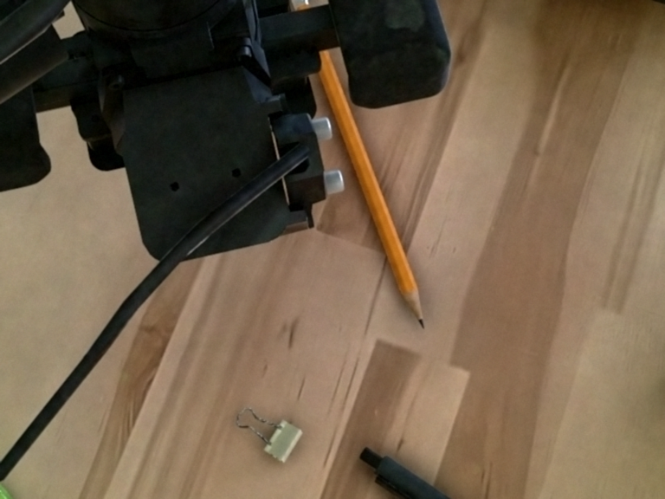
Tell me how far into the scene the black pen at (394, 482) sits, measured from the camera.
Answer:
463 mm
What's the z-distance of the spot at pixel (219, 281) from the camera?
Answer:
502 mm
Between the spot at pixel (640, 100) and the black pen at (394, 482), how far is it?
Answer:
218 mm
In three-dimensional space, how far apart are the spot at pixel (637, 16) and the orange pencil at (373, 199)?
Answer:
164 mm
Depth reading at the orange pencil at (373, 199)?
Answer:
504 mm
